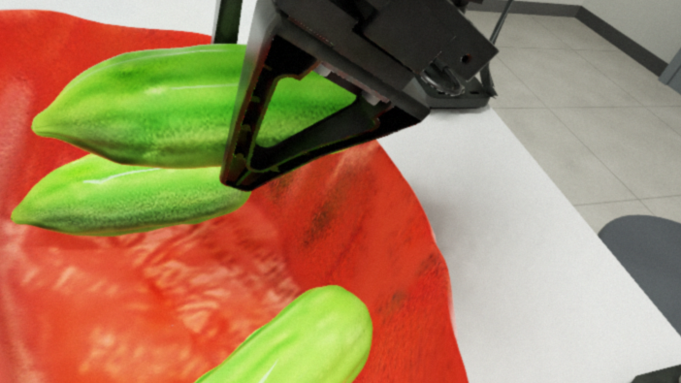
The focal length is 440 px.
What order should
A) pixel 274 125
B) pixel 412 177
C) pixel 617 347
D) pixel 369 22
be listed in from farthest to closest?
1. pixel 412 177
2. pixel 617 347
3. pixel 274 125
4. pixel 369 22

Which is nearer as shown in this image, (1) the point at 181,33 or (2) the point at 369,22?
(2) the point at 369,22

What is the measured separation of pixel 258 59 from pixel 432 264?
0.12 metres

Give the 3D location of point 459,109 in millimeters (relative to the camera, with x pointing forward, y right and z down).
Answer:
(429, 117, -81)

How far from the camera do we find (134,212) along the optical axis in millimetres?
239

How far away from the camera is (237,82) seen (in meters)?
0.15

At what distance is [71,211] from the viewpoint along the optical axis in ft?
0.75

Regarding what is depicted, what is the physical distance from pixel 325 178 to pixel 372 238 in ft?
0.17

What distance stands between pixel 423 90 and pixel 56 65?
289mm

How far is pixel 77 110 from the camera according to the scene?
15.0 centimetres

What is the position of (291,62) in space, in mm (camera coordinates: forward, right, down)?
(127, -14, -38)

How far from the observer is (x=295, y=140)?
16.4 centimetres

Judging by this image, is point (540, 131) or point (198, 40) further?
point (540, 131)

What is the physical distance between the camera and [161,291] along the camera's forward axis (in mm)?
239

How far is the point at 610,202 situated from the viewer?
5.170 feet

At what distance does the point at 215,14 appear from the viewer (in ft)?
0.59

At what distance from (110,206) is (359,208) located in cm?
13.2
